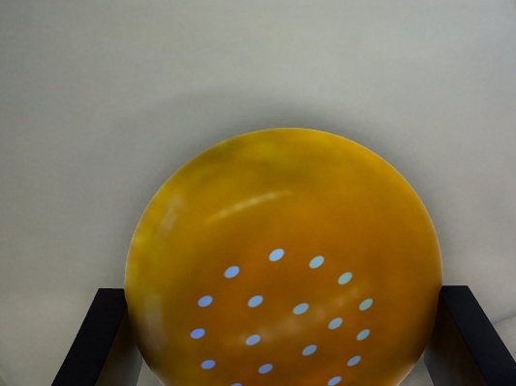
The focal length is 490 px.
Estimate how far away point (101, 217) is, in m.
0.129
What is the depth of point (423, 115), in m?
0.120
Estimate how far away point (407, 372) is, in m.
0.111
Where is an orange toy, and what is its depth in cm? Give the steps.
Location: (355, 242)
Edge pixels: (127, 256), (441, 256)
Span in pixels = 441 − 127 = 314 px
Physical span ≈ 6.6 cm
Depth = focal length × physical span / span in pixels = 490 × 6.6 / 314 = 10.3 cm
